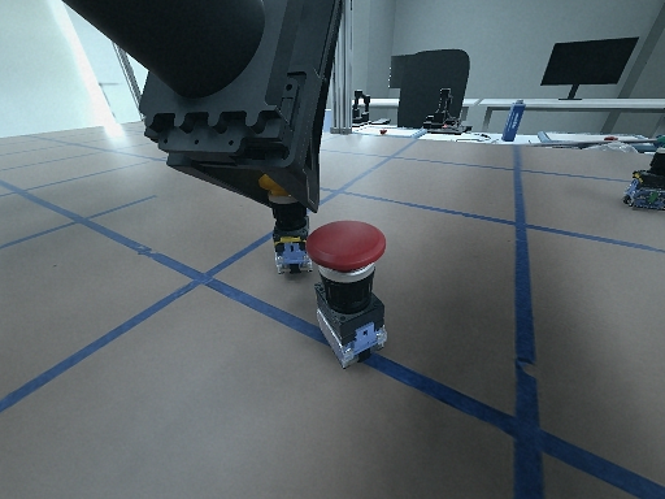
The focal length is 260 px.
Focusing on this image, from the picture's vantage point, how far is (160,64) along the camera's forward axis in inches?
3.82

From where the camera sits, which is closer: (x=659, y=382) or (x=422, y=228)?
(x=659, y=382)

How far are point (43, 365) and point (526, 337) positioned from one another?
304mm

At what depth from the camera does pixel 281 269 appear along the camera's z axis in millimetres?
214

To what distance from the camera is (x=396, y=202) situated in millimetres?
358

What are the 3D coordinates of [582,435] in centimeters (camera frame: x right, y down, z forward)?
(11.7, 8.7, 12.0)

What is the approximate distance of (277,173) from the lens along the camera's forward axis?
0.125 meters

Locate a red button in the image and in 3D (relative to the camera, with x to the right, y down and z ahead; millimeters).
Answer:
[350,276], at (8, 12, 117)

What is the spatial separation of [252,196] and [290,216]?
0.100ft

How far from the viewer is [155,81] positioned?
0.126 meters

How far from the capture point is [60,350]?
0.550 feet

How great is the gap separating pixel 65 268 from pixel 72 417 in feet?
0.585

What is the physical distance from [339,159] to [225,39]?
1.608ft

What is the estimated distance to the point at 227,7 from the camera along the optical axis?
91mm

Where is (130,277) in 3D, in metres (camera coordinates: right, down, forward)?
(-0.181, 0.025, 0.230)

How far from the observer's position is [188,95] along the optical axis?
0.114 metres

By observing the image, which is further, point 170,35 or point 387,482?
point 387,482

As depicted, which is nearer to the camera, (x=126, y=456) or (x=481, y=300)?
(x=126, y=456)
